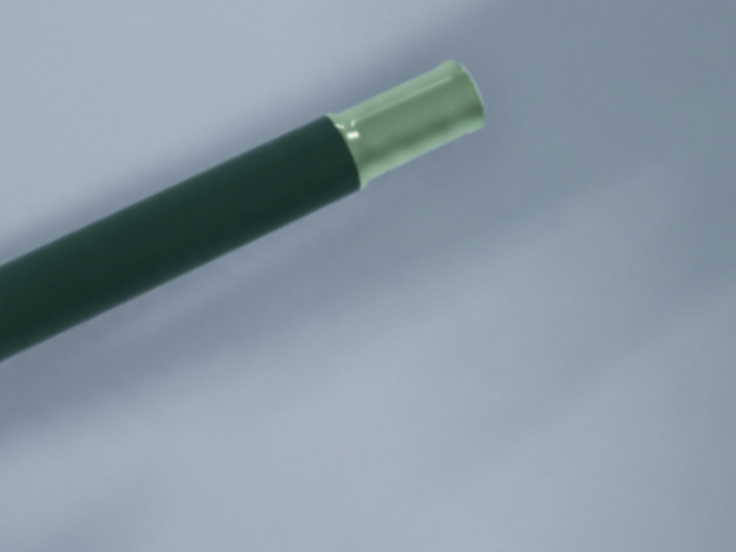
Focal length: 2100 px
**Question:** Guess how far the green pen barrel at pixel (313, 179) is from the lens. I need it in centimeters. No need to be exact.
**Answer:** 26 centimeters.

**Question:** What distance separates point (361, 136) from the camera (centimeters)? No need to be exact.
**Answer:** 27 centimeters.

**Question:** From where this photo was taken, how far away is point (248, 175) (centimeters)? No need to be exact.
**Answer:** 26 centimeters.

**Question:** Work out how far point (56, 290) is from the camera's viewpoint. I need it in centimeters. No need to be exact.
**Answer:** 26 centimeters.

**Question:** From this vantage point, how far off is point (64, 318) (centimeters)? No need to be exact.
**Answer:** 26 centimeters.

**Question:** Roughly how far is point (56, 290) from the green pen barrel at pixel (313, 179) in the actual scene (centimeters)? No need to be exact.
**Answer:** 4 centimeters.

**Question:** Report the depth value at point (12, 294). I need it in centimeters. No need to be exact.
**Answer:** 26 centimeters.

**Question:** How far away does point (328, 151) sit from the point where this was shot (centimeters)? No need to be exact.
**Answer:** 27 centimeters.

